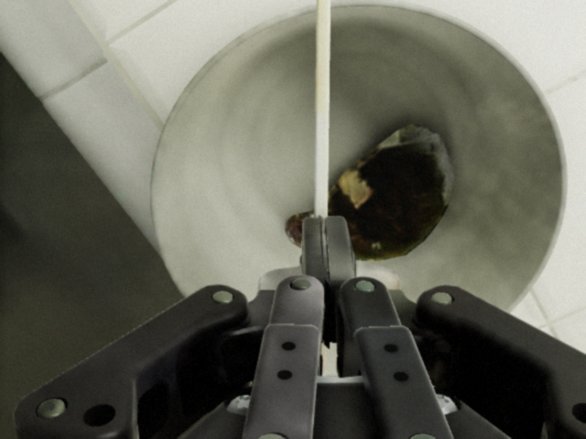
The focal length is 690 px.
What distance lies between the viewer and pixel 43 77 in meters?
0.288

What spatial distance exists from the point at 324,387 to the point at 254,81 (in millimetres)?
165

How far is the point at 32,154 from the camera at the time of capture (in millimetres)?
1309

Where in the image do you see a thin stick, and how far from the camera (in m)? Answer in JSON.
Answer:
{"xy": [323, 88], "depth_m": 0.191}

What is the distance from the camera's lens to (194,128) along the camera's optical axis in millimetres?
259

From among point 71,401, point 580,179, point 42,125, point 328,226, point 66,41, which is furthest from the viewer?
point 42,125

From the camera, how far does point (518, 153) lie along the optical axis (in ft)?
0.853

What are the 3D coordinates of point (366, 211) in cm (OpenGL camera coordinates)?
(3.2, 0.3, -30.0)

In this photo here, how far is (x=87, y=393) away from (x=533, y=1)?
228 millimetres

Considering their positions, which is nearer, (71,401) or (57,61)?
(71,401)

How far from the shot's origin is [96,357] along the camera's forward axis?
145 millimetres

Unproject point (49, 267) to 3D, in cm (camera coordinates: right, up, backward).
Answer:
(-49.8, -9.9, -142.2)

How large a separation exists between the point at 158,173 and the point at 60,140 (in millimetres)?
1133

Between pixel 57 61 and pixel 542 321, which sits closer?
pixel 57 61

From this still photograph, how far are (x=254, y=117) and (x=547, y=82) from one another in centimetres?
12.3

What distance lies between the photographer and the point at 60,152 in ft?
4.286

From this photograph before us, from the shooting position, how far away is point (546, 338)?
0.150 m

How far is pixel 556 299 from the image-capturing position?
0.336 m
